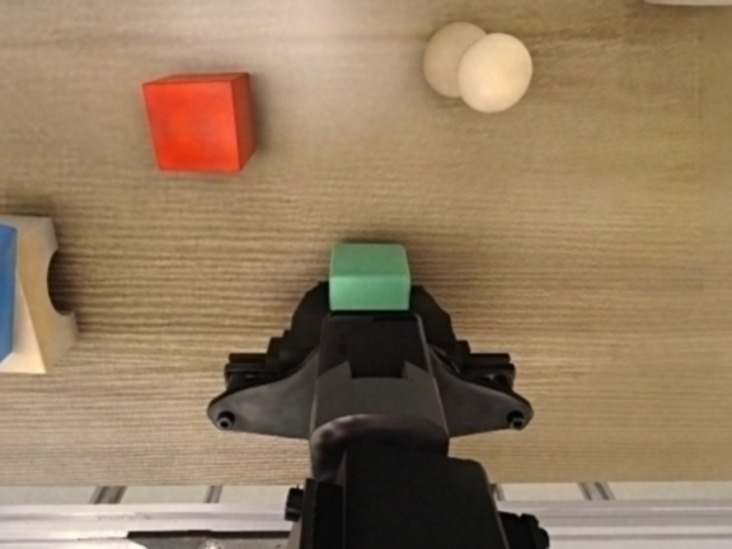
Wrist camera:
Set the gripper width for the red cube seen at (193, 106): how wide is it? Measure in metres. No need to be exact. 0.04
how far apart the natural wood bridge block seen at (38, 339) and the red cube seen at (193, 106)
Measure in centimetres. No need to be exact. 12
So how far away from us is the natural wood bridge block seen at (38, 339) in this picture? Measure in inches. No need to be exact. 8
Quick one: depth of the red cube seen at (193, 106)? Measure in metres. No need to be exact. 0.16
